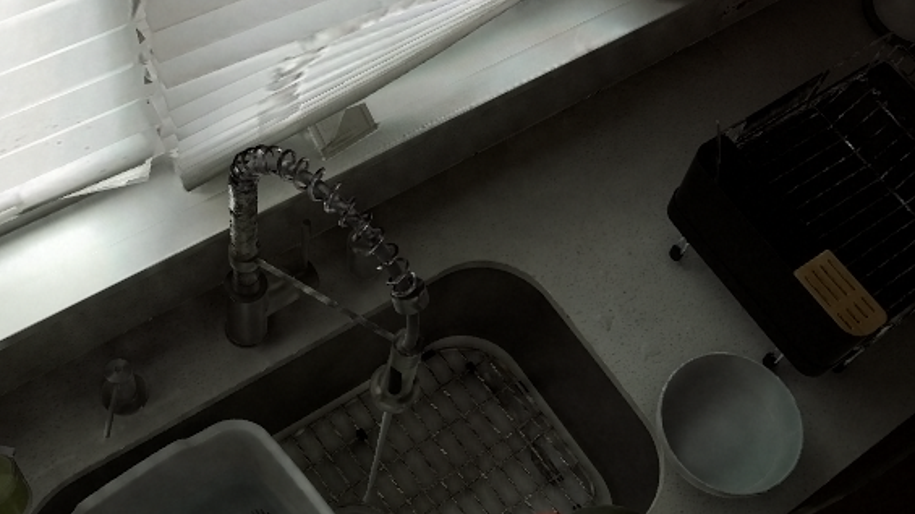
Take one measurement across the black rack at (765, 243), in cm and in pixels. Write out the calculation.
True span ≈ 29.6 cm
Edges: (693, 158), (854, 348)
Span in the image = √((854 - 693)² + (348 - 158)²) = 249 px
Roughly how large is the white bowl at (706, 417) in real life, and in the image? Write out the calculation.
True span ≈ 18.5 cm
Edges: (674, 371), (783, 480)
Span in the image = √((783 - 674)² + (480 - 371)²) = 154 px
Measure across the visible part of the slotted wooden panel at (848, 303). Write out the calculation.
True span ≈ 10.9 cm
Edges: (810, 261), (873, 330)
Span in the image = √((873 - 810)² + (330 - 261)²) = 93 px
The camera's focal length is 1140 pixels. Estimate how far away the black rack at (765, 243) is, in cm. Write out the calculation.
Depth = focal length × true span / span in the image = 1140 × 29.6 / 249 = 135.5 cm
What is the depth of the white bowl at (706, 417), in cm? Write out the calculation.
Depth = focal length × true span / span in the image = 1140 × 18.5 / 154 = 136.9 cm
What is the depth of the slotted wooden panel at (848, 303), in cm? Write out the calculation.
Depth = focal length × true span / span in the image = 1140 × 10.9 / 93 = 133.6 cm
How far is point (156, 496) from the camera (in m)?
1.363
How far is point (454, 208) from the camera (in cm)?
151.5
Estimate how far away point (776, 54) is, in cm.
175.1
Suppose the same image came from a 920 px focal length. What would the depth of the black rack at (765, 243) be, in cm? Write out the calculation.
Depth = focal length × true span / span in the image = 920 × 29.6 / 249 = 109.4 cm
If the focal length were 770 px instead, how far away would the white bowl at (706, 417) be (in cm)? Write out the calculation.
Depth = focal length × true span / span in the image = 770 × 18.5 / 154 = 92.5 cm
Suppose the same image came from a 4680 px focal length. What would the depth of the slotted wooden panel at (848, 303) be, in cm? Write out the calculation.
Depth = focal length × true span / span in the image = 4680 × 10.9 / 93 = 548.5 cm
